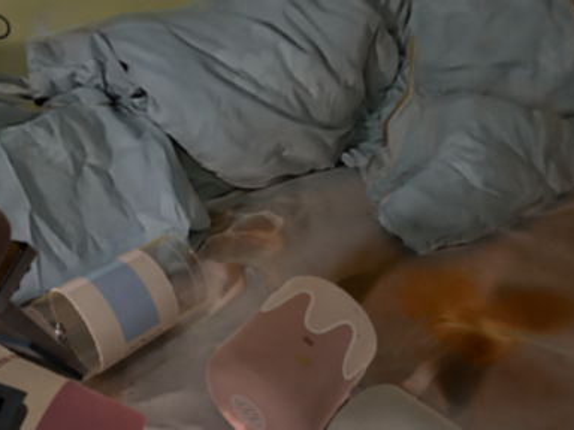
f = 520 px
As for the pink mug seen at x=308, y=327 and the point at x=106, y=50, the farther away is the point at x=106, y=50.
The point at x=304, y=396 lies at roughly 30.1 centimeters from the camera.
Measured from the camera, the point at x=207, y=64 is 60.1 centimeters away.
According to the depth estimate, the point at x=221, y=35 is 61.9 centimeters from the camera.
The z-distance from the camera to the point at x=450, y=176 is 56.7 centimeters.
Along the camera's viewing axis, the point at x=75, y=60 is 62.0 centimeters out.
